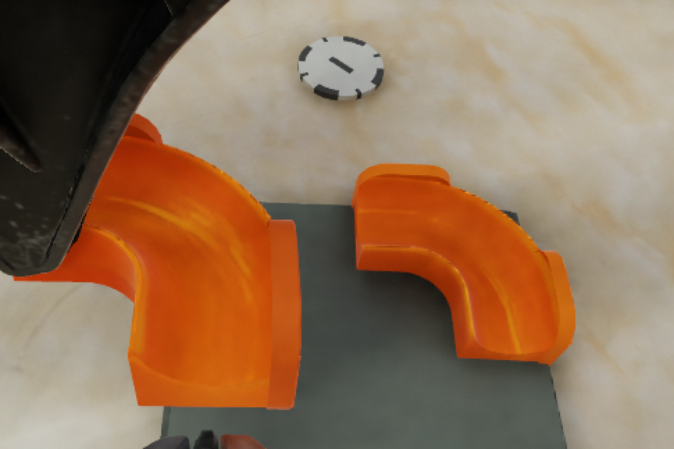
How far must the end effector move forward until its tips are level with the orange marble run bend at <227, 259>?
63 mm

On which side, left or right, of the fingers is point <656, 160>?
Right

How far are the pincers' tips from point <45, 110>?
59 mm

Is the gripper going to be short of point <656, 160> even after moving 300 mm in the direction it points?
No

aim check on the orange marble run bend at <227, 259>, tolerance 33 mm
Yes

